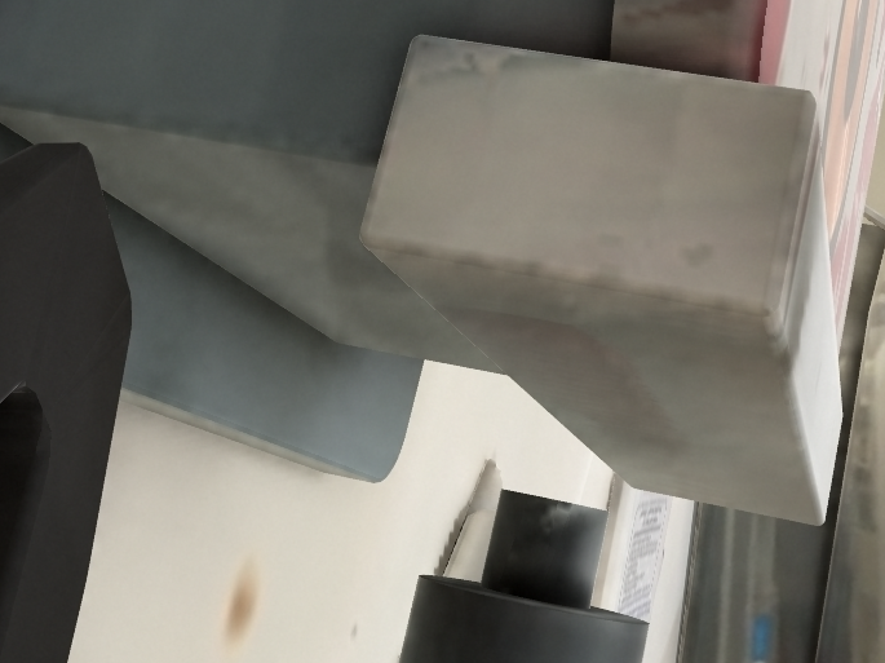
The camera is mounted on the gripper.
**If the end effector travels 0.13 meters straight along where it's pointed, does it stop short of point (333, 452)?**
no

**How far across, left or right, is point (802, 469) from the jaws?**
The lateral shift required before the jaws line up with point (802, 469) is 0.018 meters right.

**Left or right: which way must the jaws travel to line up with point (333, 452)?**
The lateral correction needed for point (333, 452) is to the left.

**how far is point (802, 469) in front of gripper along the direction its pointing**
For the fingertips to be even with point (802, 469), the arm must advance 0.018 meters.

